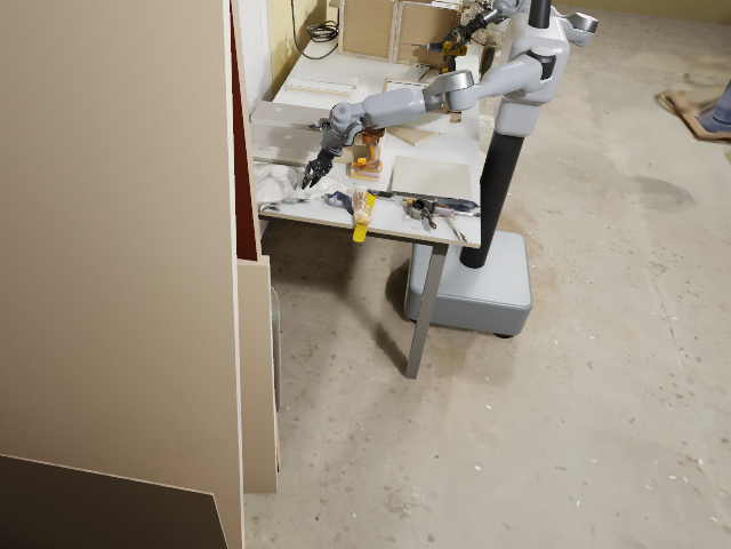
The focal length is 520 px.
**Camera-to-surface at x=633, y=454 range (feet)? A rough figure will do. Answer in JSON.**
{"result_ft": 7}

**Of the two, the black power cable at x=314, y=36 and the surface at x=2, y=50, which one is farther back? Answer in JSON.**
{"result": "black power cable at x=314, y=36"}

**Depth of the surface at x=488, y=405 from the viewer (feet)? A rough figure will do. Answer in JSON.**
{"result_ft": 8}

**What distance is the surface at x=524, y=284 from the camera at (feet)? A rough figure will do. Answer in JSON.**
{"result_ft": 8}

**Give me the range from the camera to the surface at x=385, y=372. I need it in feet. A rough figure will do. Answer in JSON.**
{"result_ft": 8}

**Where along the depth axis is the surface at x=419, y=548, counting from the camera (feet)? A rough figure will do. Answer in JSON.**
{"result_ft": 6}

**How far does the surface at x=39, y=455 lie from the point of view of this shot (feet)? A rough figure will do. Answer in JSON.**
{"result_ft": 4}

